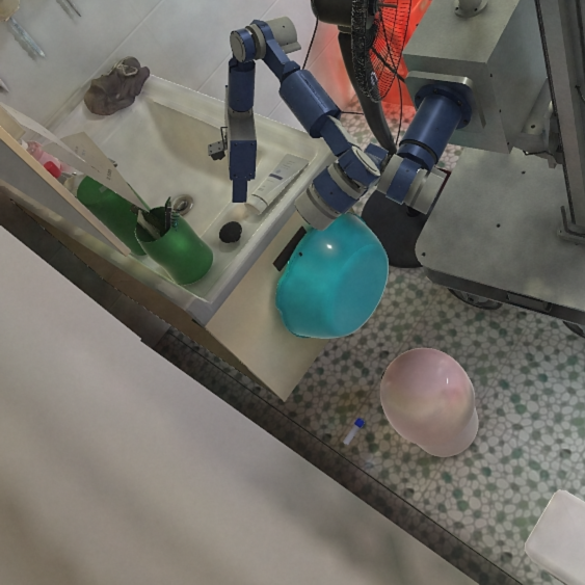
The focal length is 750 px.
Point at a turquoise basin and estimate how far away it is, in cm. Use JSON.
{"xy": [336, 277], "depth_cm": 166.1}
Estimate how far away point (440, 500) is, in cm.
199.8
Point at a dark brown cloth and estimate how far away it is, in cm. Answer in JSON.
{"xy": [122, 88], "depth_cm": 199.3}
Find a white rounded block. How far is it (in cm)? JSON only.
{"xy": [579, 547], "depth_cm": 121.1}
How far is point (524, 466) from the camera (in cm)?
197.0
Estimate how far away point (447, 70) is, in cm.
143.1
